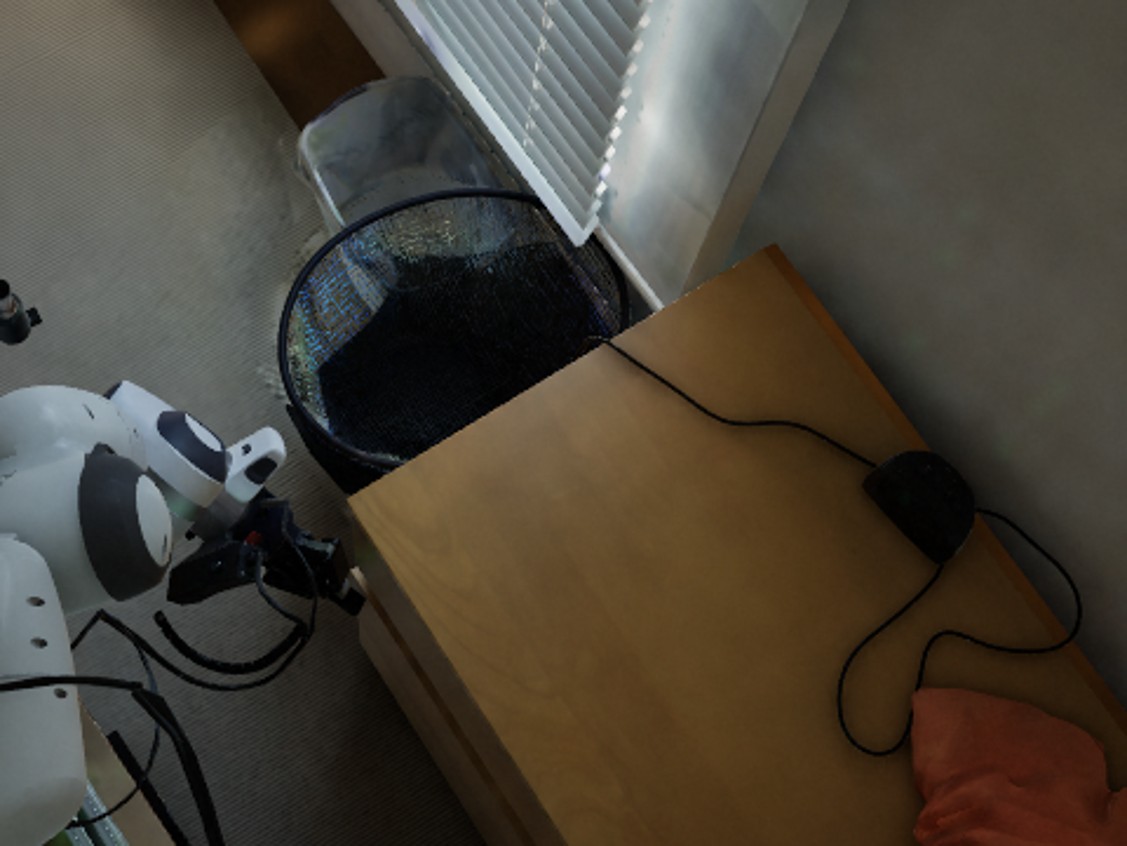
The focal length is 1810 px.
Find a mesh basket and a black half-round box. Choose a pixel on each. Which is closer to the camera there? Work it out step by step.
Mesh basket: pixel (372, 459), depth ≈ 195.0 cm
Black half-round box: pixel (907, 499), depth ≈ 160.5 cm
Comparison: 160.5 < 195.0
Closer to the camera: black half-round box
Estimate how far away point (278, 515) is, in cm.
183.5
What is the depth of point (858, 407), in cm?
166.4
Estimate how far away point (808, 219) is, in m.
1.691
